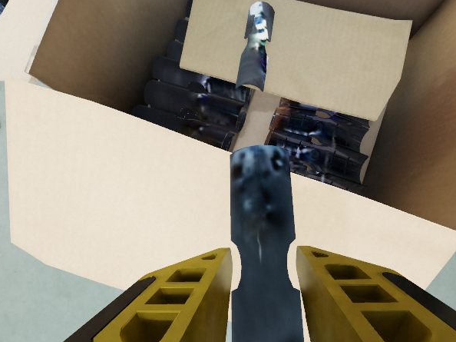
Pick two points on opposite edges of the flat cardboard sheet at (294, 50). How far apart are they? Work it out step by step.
Actual size ≈ 26.7 cm
Opposite edges: (187, 28), (401, 72)
Size in pixels = √((401 − 187)² + (72 − 28)²) = 218 px
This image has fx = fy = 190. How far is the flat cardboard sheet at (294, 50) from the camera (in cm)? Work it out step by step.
Depth = focal length × actual size ÷ size in pixels = 190 × 26.7 ÷ 218 = 23.3 cm
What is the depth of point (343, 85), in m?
0.231
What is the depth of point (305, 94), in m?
0.230
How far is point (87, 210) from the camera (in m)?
0.149
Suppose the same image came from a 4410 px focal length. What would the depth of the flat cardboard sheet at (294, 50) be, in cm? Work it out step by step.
Depth = focal length × actual size ÷ size in pixels = 4410 × 26.7 ÷ 218 = 540.1 cm
